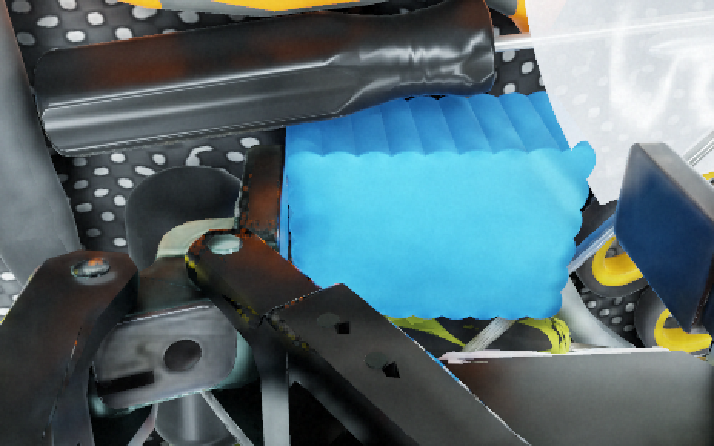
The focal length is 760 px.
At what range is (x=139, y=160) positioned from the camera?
0.599ft

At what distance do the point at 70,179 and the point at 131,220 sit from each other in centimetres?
2.7

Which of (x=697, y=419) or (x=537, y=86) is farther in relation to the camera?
(x=537, y=86)

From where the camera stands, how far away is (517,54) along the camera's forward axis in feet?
0.604

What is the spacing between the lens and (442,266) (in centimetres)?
17.1

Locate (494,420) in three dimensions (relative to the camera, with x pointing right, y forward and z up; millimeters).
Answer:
(14, 75, -20)

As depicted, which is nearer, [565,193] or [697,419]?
[697,419]

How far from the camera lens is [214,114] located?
15.4 cm

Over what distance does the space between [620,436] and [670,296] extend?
64 mm

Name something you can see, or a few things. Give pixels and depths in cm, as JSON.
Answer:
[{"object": "black fluted screwdriver", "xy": [97, 76], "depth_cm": 15.1}, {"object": "long steel rod", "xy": [707, 145], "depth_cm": 17.2}]

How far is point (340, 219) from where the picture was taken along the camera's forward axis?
0.165 m

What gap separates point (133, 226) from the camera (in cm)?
16.6

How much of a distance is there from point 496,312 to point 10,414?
121mm

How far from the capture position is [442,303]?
0.581ft

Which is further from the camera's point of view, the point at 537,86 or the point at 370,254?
the point at 537,86

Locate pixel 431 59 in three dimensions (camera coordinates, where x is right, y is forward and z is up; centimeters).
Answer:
(1.5, 15.4, 3.3)

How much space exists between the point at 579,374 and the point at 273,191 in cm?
6.1

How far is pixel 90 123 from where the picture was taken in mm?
153
